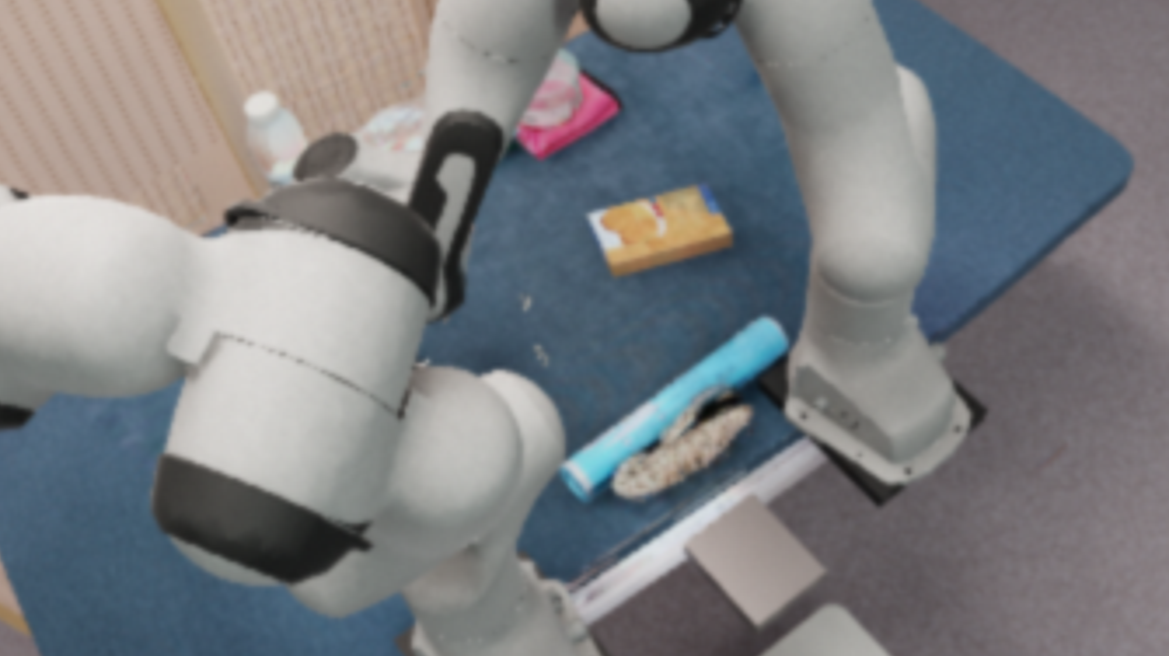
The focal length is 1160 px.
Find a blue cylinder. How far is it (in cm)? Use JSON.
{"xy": [601, 465], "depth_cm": 123.6}
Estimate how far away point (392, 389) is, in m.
0.578
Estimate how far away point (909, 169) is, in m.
0.950
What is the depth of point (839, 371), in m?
1.199
